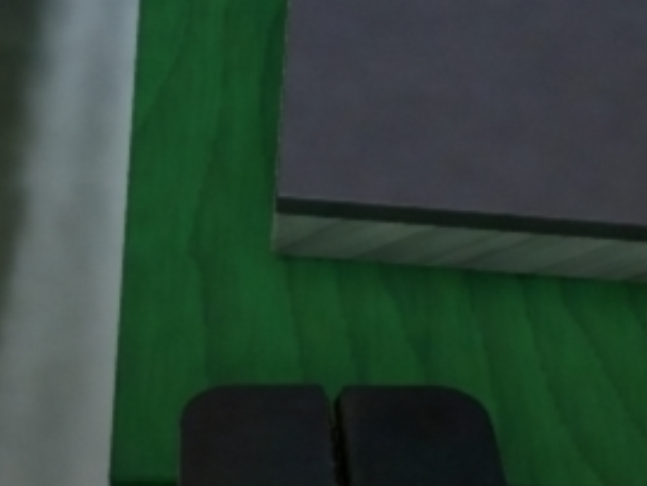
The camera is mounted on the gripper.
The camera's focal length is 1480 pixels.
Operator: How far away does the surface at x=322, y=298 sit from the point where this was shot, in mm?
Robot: 118
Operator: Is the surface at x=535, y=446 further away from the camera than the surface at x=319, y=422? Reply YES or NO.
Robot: YES
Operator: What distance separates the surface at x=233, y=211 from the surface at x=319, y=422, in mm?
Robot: 50
